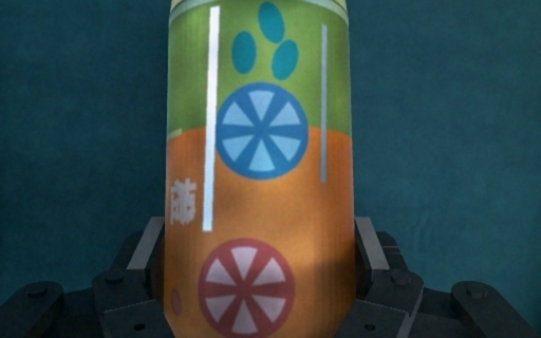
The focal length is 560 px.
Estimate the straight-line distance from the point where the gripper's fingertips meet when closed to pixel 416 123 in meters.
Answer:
0.119

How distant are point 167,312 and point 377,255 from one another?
0.065 m

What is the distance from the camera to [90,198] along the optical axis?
0.913 feet

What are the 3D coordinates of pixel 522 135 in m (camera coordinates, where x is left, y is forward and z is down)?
(-0.122, 0.272, -0.016)

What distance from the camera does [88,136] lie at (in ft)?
0.904

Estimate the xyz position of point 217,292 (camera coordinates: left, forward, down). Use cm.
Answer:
(1.5, 15.4, 3.4)

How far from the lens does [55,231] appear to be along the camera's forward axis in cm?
28.0

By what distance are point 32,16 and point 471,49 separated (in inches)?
8.34

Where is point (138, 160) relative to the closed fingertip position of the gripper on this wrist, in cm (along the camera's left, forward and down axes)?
(6.1, 8.4, -3.0)

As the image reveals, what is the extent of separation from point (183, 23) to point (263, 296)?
0.282 feet

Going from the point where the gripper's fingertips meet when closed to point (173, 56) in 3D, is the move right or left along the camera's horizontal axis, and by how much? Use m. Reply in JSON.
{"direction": "left", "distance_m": 0.027}

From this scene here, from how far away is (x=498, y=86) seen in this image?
0.886 feet

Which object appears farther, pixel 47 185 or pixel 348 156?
pixel 47 185

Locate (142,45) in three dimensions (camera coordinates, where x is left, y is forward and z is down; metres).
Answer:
(0.062, 0.271, -0.059)

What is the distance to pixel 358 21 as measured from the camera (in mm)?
269

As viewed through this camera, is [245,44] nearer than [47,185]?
Yes

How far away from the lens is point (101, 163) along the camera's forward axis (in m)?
0.277

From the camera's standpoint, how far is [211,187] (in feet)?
0.520

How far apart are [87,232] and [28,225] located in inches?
1.17

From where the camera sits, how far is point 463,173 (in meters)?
0.274

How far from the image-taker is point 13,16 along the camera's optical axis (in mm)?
271

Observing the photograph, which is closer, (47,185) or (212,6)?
(212,6)

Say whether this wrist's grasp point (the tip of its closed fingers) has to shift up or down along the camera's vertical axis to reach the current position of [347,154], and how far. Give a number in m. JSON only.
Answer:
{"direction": "up", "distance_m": 0.030}

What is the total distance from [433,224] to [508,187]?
4.0 centimetres

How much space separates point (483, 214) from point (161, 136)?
0.163 metres
